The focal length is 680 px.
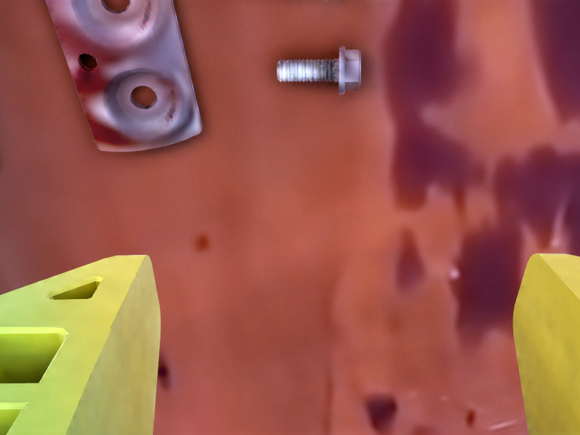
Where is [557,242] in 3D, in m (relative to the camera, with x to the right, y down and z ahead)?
(0.090, 0.008, 0.229)

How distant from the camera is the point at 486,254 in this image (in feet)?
0.75

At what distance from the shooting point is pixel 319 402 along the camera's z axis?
10.38 inches

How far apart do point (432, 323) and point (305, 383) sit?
0.172 feet

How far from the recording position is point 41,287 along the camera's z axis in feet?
0.25

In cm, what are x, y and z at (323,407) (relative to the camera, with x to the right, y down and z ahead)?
(1.3, 7.4, 26.6)

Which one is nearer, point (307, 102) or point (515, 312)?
point (515, 312)

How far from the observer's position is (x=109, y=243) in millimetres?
210

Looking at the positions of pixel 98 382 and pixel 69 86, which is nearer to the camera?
pixel 98 382

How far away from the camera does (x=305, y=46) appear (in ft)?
0.59

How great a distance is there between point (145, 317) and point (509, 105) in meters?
0.14

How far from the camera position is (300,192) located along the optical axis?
0.676ft

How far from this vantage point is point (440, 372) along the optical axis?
0.26 m

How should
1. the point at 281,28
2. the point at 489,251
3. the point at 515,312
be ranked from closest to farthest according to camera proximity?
the point at 515,312 < the point at 281,28 < the point at 489,251

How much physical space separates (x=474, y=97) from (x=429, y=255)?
2.24 inches

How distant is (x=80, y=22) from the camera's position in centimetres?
16.5

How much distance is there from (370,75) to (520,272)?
95 millimetres
